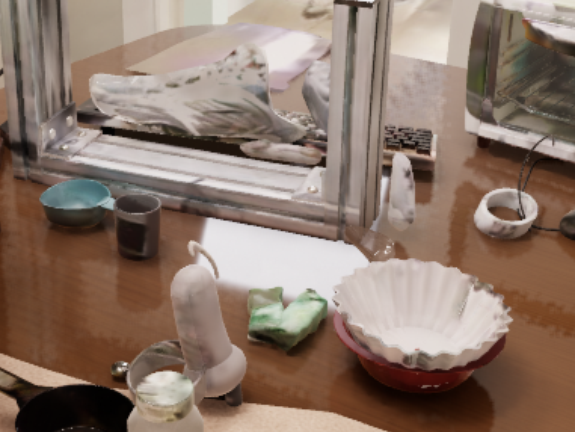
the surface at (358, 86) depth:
1138 mm
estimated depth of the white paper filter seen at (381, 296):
1046 mm
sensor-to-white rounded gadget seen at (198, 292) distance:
910 mm
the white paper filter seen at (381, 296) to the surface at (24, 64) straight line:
501 mm
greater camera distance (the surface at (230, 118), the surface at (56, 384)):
the surface at (230, 118)
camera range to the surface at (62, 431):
913 mm
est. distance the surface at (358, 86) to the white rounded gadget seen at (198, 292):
329 mm
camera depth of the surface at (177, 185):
1261 mm
